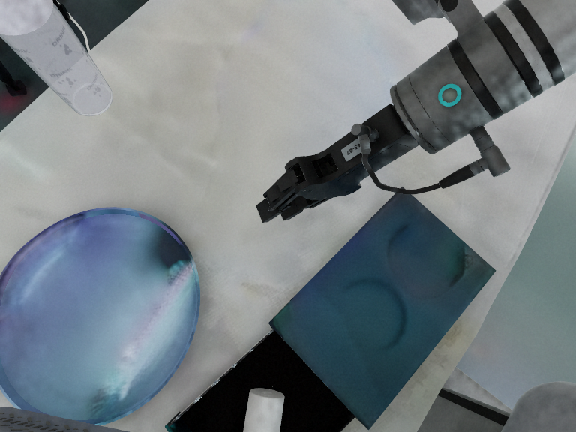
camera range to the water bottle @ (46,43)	15 inches
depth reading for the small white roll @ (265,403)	15 inches
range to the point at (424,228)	17 inches
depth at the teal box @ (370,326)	16 inches
